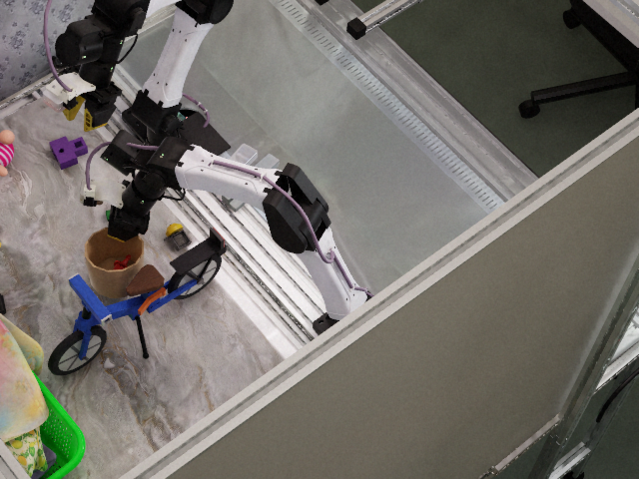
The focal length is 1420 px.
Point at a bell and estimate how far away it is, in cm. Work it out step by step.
Position in the image: (175, 233)
Opposite edges: (168, 225), (182, 249)
Span in the image = sqrt((182 - 168)^2 + (249 - 225)^2) = 28 px
Actual span: about 5.2 cm
Depth = focal length * actual span / span in the image = 1420 * 5.2 / 28 = 263.7 cm
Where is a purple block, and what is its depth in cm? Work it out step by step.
Position in the image: (62, 152)
Opposite edges: (54, 156), (85, 144)
Span in the image = sqrt((85 - 54)^2 + (156 - 144)^2) = 33 px
Actual span: about 6.7 cm
Depth = focal length * actual span / span in the image = 1420 * 6.7 / 33 = 288.3 cm
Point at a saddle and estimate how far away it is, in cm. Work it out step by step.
Position in the image: (142, 280)
Opposite edges: (133, 296), (158, 271)
Span in the image = sqrt((158 - 133)^2 + (296 - 271)^2) = 35 px
Actual span: about 6.3 cm
Depth = focal length * actual span / span in the image = 1420 * 6.3 / 35 = 255.6 cm
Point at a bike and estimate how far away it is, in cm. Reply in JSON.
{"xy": [186, 281], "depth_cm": 262.3}
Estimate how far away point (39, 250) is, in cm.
271.9
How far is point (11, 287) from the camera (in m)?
2.67
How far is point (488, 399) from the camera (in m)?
2.16
